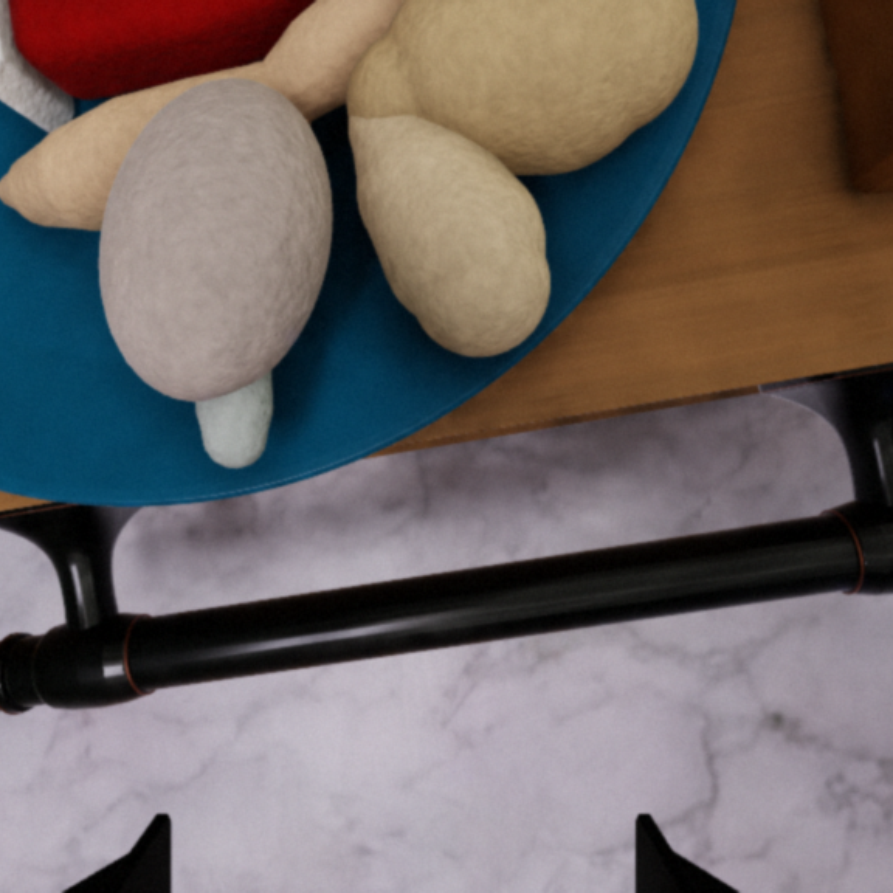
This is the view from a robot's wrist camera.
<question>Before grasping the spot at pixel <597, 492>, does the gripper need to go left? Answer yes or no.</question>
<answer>no</answer>
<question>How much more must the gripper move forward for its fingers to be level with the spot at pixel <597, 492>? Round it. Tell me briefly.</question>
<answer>14 cm.</answer>
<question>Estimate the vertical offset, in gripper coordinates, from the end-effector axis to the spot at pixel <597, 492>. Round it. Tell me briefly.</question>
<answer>Move 6 cm up.</answer>
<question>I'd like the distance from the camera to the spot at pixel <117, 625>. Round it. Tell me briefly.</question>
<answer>I'd estimate 20 cm.</answer>
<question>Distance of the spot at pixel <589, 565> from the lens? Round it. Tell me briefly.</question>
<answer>19 cm or so.</answer>
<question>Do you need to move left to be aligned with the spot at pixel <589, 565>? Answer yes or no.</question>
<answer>no</answer>
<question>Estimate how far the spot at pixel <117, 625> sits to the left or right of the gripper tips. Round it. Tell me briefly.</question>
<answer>Looks like 8 cm to the left.</answer>
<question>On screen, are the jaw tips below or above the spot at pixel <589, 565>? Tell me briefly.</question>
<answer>In the frame, the jaw tips are below the spot at pixel <589, 565>.</answer>
